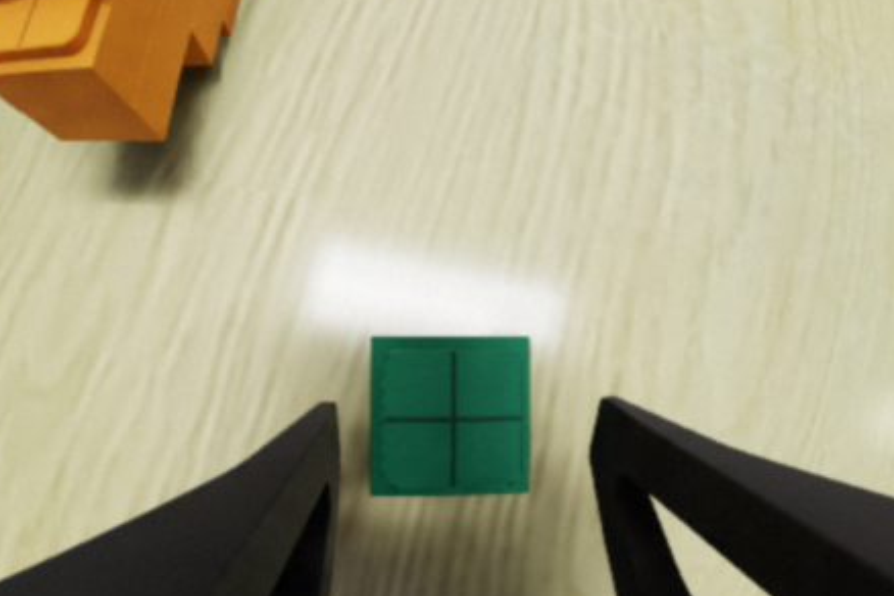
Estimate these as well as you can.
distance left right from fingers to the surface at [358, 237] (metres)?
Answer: It comes to 0.024 m to the left.
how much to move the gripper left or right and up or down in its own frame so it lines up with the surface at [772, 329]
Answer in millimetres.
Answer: You'd move 102 mm to the right and 11 mm down.
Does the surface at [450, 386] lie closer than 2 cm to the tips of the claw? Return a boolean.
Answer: true
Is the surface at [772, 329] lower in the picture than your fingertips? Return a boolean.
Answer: False.
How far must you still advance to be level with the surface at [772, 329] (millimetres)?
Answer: 52 mm from the fingertips.
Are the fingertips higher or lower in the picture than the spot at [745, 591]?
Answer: The fingertips are higher in the picture.
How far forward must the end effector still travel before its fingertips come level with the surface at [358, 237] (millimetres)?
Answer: The surface at [358, 237] is 65 mm ahead.
